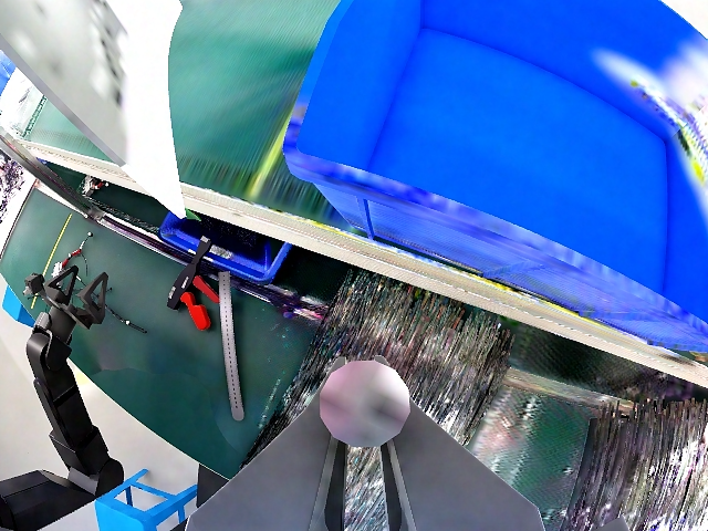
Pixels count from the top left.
The distance from pixel x=437, y=87 to the blue bin at x=240, y=254 is 0.575 meters.
The estimated distance from pixel x=379, y=71 to pixel x=202, y=309 is 0.612 meters.
Pixel x=379, y=71 has a depth from the camera of 0.235 meters.
In this image, the depth of the blue bin at x=240, y=254 is roughly 0.710 meters.
The vector from pixel x=606, y=154 to pixel x=437, y=395 has a length of 0.488 meters.
Pixel x=441, y=25 lies at roughly 0.301 meters from the camera.
The distance between the lens and pixel x=437, y=87 is 0.298 meters.
